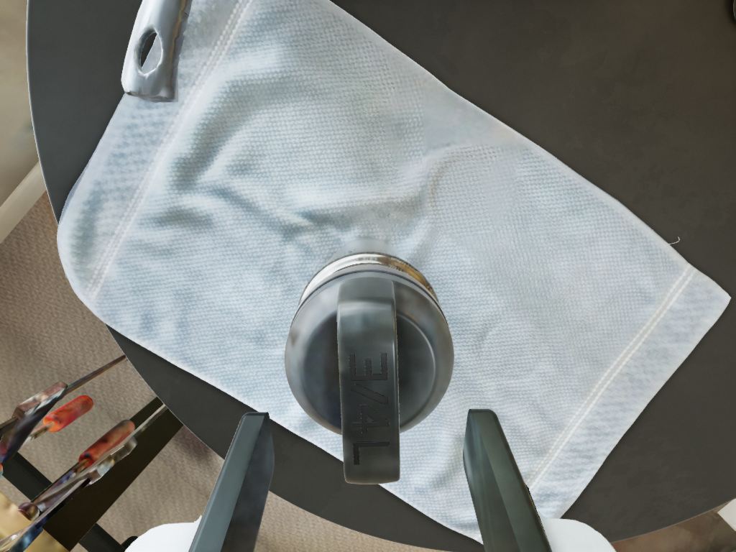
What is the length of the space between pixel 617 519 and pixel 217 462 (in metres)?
1.22

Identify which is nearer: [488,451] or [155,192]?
[488,451]

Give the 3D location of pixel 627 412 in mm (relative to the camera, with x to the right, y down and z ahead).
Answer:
(305, 160, 424)

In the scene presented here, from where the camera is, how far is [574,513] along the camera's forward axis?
448 millimetres

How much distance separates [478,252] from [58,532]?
621 mm

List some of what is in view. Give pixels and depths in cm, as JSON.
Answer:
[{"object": "frying pan", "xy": [157, 87], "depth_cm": 28.4}, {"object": "black lid", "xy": [356, 354], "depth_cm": 11.6}]

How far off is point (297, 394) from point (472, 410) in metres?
0.09

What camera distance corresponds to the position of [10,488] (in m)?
1.27

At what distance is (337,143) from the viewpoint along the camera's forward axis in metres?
0.38

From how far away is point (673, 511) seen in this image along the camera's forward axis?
448 mm

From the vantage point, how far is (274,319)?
0.41m

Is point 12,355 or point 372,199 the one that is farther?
point 12,355

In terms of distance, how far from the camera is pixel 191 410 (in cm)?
42.6

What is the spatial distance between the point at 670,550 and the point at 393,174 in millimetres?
1830

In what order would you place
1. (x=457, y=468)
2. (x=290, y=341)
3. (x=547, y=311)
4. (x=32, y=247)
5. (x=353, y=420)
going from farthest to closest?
(x=32, y=247) → (x=457, y=468) → (x=547, y=311) → (x=290, y=341) → (x=353, y=420)

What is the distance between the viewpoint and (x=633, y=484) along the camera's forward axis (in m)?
0.44

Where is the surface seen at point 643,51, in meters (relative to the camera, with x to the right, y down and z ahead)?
(0.281, -0.229, 0.368)

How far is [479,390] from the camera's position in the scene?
0.42 metres
